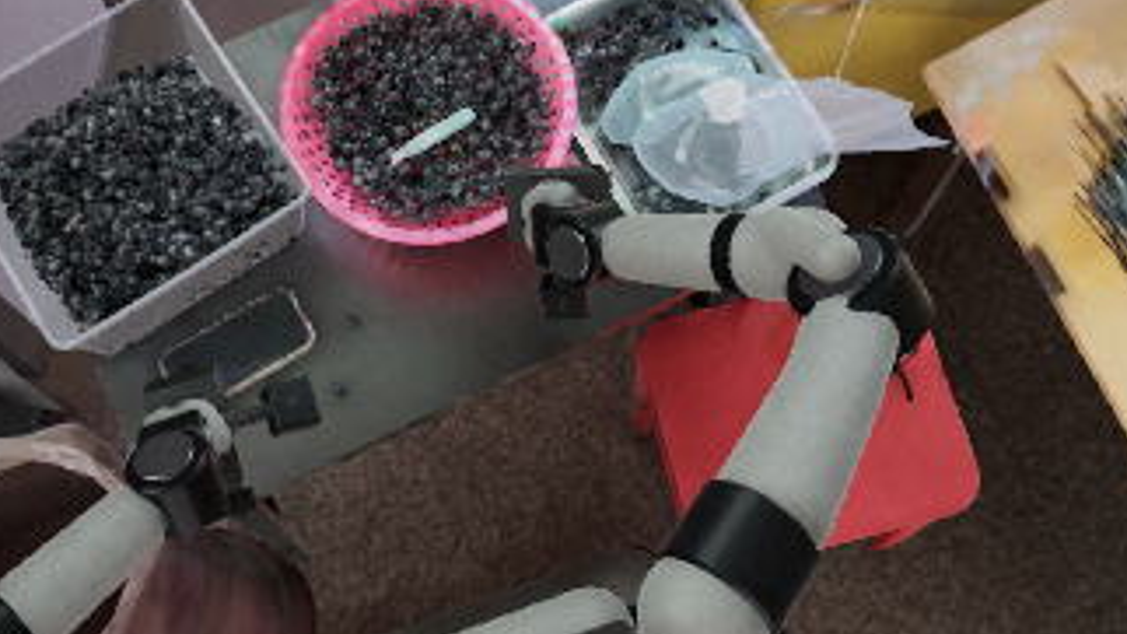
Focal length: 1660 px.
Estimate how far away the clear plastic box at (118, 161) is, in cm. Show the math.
True span ~ 31.2 cm
Opposite edges: (49, 45), (200, 297)
Span in the image = sqrt((200 - 49)**2 + (297 - 45)**2) = 294 px
Depth = focal length * true span / span in the image = 1660 * 31.2 / 294 = 176.2 cm
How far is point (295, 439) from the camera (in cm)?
171.4
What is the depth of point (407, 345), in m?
1.75
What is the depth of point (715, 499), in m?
1.04
